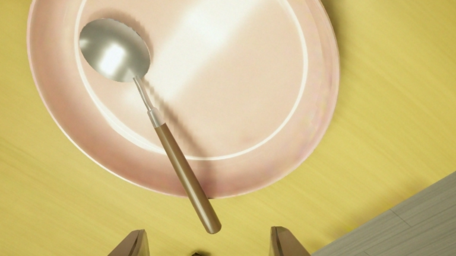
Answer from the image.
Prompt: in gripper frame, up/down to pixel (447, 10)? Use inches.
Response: up by 0.6 in

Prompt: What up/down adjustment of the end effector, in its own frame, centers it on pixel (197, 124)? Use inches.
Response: down by 3.1 in

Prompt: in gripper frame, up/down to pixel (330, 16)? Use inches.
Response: up by 0.4 in

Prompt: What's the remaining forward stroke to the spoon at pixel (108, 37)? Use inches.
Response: 8.3 in

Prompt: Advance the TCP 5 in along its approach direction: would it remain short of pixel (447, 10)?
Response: yes

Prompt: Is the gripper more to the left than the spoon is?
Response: no

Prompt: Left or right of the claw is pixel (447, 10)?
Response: right

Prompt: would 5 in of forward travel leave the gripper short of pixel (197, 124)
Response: yes

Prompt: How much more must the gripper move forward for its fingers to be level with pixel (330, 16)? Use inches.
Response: 7.7 in

